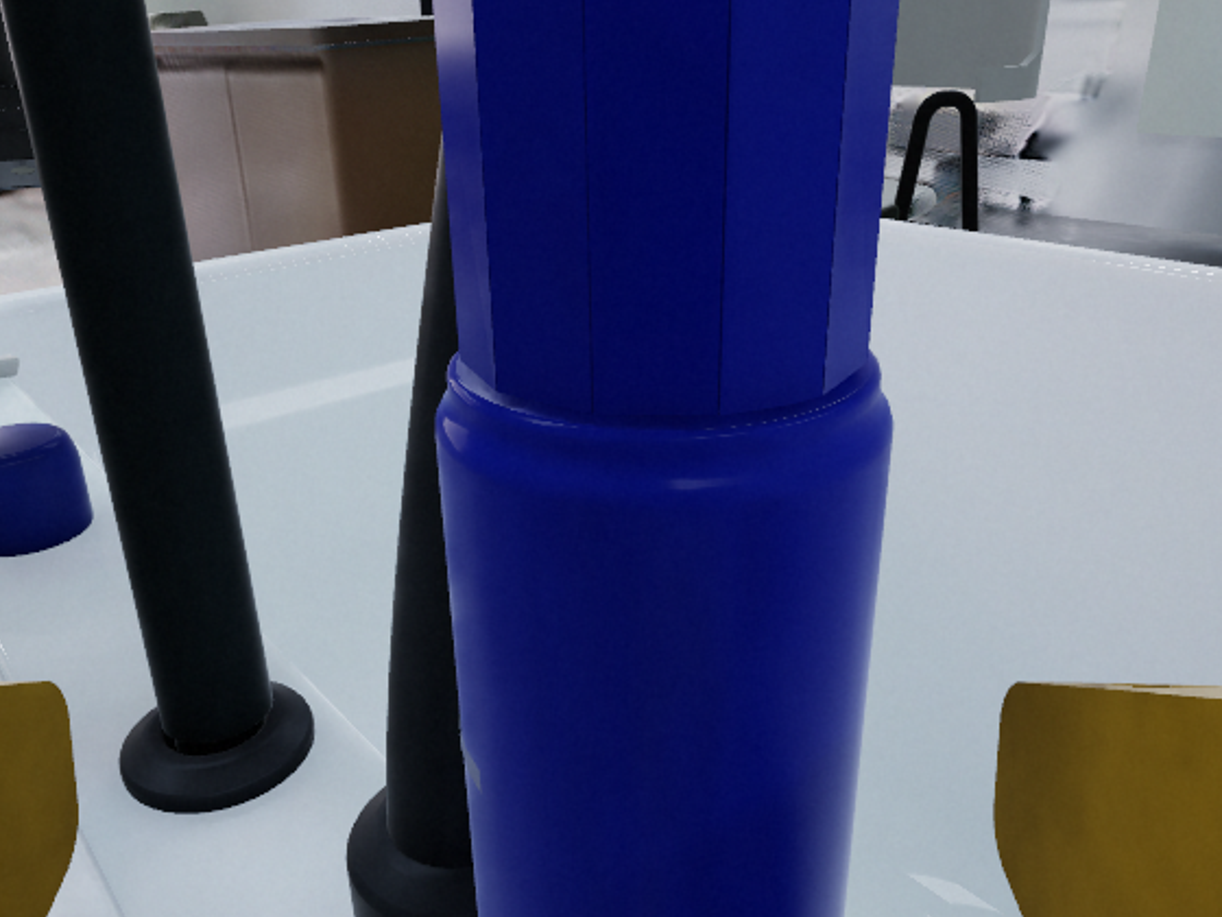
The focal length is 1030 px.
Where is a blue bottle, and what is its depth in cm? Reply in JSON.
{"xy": [725, 623], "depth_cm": 8.5}
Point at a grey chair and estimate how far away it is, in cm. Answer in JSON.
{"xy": [1002, 7], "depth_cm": 172.7}
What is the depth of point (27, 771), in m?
0.075
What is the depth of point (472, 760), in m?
0.106
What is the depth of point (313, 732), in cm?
26.5
